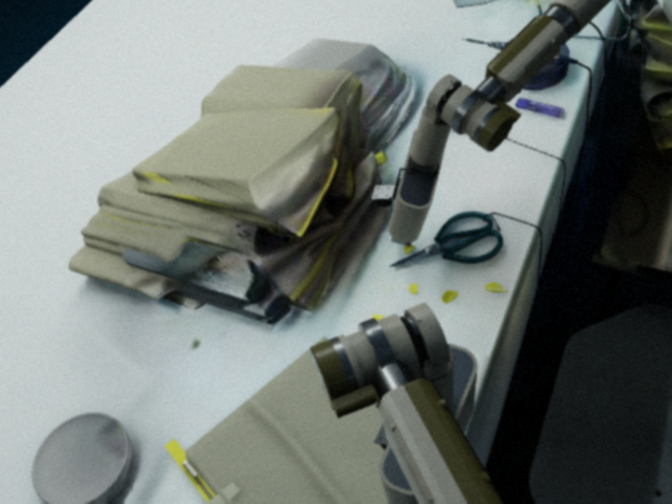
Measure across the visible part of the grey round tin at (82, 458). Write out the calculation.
Physical span ~ 13.4 cm
Edge pixels: (34, 458), (133, 458)
Apparent span = 133 - 34 = 99 px
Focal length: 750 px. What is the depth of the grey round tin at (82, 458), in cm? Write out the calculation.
Distance = focal length * physical span / apparent span = 750 * 13.4 / 99 = 101.5 cm
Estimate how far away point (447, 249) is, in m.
1.154
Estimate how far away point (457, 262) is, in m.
1.147
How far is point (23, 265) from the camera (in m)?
1.275
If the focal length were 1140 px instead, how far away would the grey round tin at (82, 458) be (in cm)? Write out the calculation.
Distance = focal length * physical span / apparent span = 1140 * 13.4 / 99 = 154.3 cm
